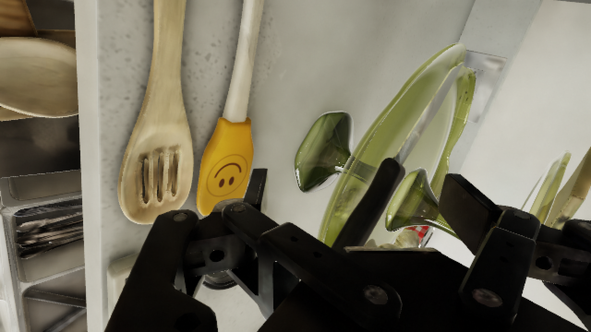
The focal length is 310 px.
How much distance separates the camera from the glass stand seen at column 413, row 194?
a) 71.3 cm
b) 34.5 cm
=> b) 34.5 cm
the depth at the tray seen at column 58, row 271?
a) 69.4 cm
b) 287.5 cm
c) 34.1 cm
d) 141.3 cm
=> c) 34.1 cm
checking depth order, the black handled knife seen at column 390, row 178 or the wooden slotted spoon seen at column 166, row 113 nearer the camera?
a) the wooden slotted spoon
b) the black handled knife
=> a) the wooden slotted spoon
Looking at this photo, is the point at column 553, row 120 farther from the camera than the kitchen utensil seen at column 225, row 148?
a) No
b) Yes
=> b) Yes
Is the point at column 0, row 319 less than 73 cm out from the lens?
a) Yes
b) No
=> a) Yes
From where the camera sits, does the point at column 556, row 219 lie nearer than the point at column 350, row 295?
a) No
b) Yes
=> a) No
